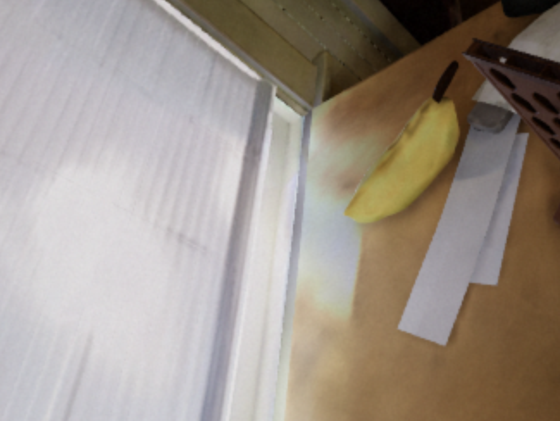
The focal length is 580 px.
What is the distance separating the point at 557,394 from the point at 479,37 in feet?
1.65

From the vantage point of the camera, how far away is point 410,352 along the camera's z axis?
66.1 cm

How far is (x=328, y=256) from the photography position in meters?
0.84

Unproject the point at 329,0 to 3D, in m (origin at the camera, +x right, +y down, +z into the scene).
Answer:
(0.123, -0.508, 1.363)

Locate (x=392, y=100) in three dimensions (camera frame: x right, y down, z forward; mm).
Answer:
(177, -172, 888)

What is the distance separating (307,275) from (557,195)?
368 millimetres

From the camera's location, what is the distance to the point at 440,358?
63.0 centimetres

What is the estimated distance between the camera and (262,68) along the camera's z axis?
1.04m

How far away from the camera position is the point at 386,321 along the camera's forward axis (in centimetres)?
70.5

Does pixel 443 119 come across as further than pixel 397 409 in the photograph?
Yes

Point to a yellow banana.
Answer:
(421, 161)

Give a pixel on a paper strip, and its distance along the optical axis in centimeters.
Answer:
(491,254), 63.7 centimeters

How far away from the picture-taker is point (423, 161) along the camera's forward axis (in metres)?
0.72

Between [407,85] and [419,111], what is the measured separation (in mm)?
177

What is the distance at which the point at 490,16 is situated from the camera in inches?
31.91

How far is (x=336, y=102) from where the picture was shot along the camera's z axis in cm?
99.7

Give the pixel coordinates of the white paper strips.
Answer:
[431, 313]

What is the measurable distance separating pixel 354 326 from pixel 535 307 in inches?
9.27
